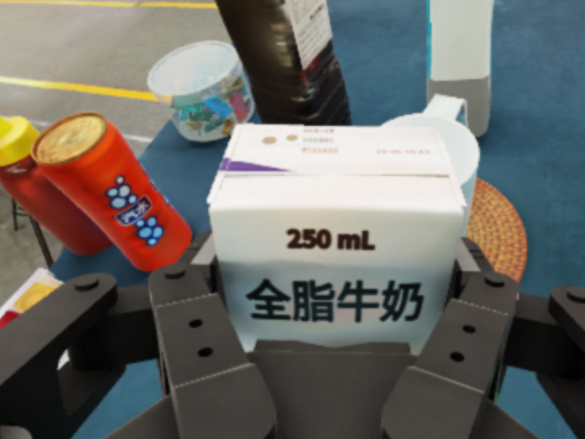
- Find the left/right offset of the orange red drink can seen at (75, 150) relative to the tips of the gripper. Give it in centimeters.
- Something like 18.1cm left.
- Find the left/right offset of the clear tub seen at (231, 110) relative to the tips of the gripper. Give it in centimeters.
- Something like 12.3cm left.
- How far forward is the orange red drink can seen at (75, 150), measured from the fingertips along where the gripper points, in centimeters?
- 15.8cm along the approach axis.
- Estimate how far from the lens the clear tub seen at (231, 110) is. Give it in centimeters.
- Approximately 49.5cm.
